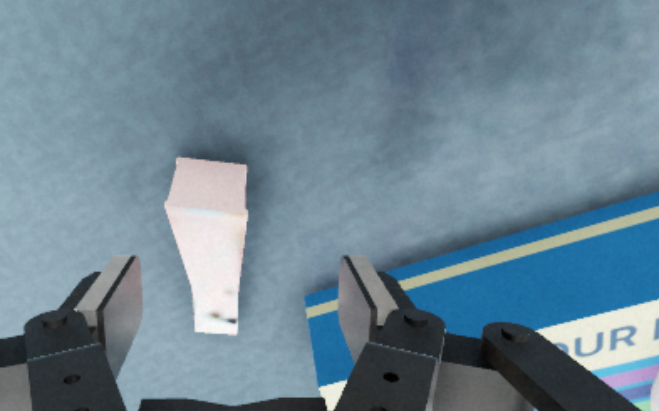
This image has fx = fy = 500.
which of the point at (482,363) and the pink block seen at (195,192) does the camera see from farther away the pink block seen at (195,192)
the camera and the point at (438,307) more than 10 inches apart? no
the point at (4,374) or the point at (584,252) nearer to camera the point at (4,374)
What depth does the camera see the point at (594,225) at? 8.4 inches
